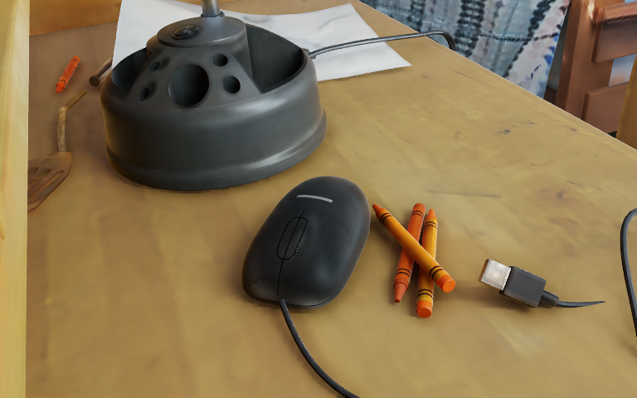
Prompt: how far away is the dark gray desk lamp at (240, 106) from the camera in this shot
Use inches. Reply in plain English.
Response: Around 16.0 inches.

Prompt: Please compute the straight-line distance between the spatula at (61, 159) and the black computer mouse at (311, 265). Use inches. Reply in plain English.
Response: It's about 10.2 inches.

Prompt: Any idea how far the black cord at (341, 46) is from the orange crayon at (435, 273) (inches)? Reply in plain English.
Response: Estimated: 13.2 inches.

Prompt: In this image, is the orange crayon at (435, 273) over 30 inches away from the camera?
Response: no

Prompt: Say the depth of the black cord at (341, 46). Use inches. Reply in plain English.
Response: Maybe 23.3 inches.

